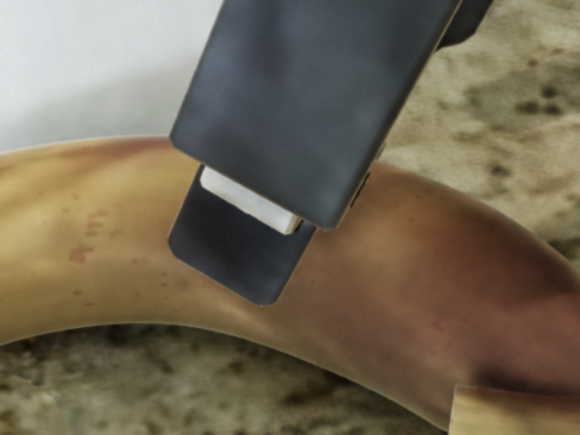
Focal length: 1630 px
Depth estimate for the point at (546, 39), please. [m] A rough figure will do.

0.41 m

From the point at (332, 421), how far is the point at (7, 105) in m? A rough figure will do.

0.10 m

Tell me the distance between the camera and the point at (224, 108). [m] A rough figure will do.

0.22 m

